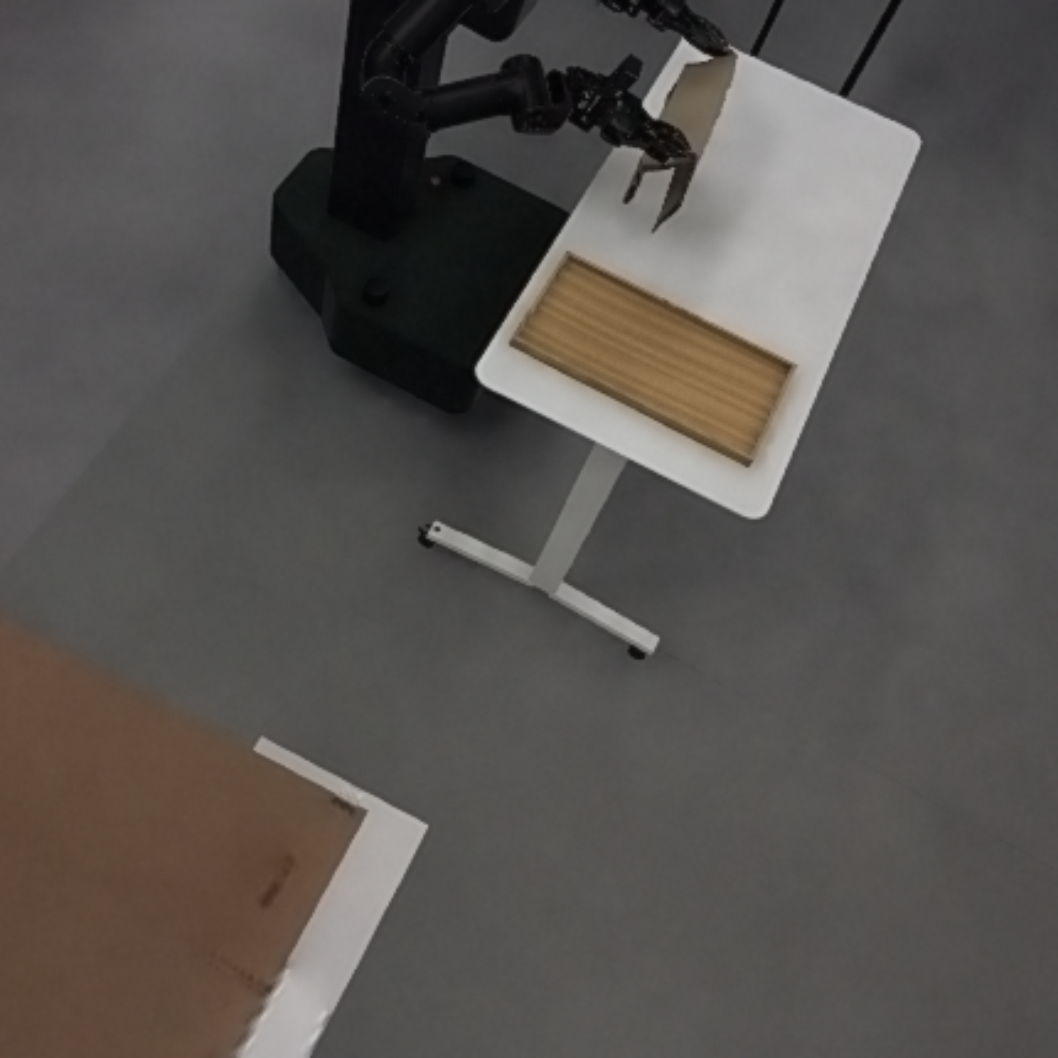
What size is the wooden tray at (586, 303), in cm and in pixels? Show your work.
True span ≈ 48.6 cm
Edges: (541, 299), (769, 413)
Span in pixels = √((769 − 541)² + (413 − 299)²) = 255 px
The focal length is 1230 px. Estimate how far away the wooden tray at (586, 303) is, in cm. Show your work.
Depth = focal length × true span ÷ span in pixels = 1230 × 48.6 ÷ 255 = 234.4 cm
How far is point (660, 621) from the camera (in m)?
2.981
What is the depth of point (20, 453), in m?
2.931
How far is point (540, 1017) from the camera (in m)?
2.479
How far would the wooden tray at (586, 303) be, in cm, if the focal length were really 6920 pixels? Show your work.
Depth = focal length × true span ÷ span in pixels = 6920 × 48.6 ÷ 255 = 1318.9 cm
